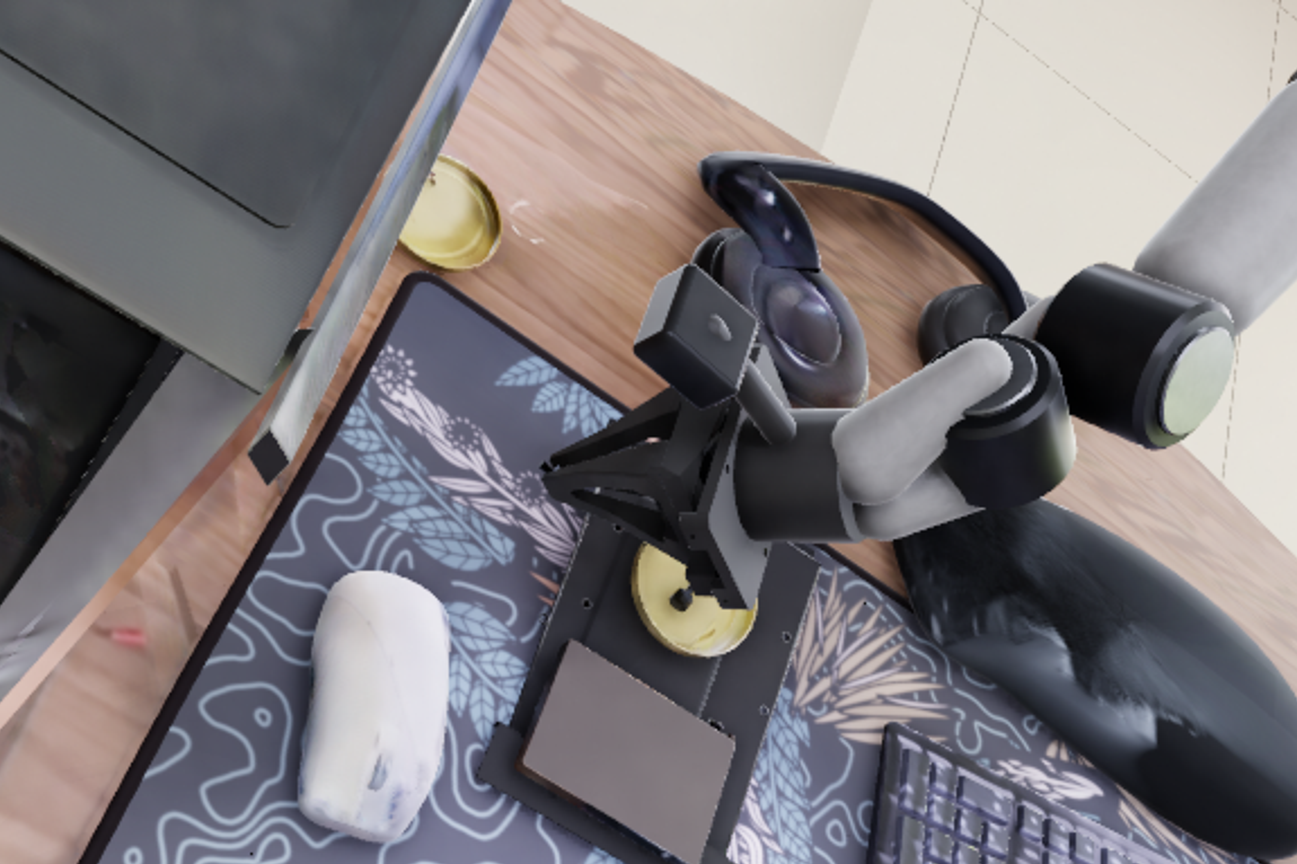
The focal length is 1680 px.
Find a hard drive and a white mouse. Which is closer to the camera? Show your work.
Hard drive: pixel (587, 732), depth ≈ 77.3 cm
White mouse: pixel (346, 752), depth ≈ 70.0 cm
Depths: 70.0 < 77.3
Closer: white mouse
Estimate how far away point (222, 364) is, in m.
0.336
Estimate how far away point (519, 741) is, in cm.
76.6
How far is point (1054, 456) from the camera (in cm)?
67.7
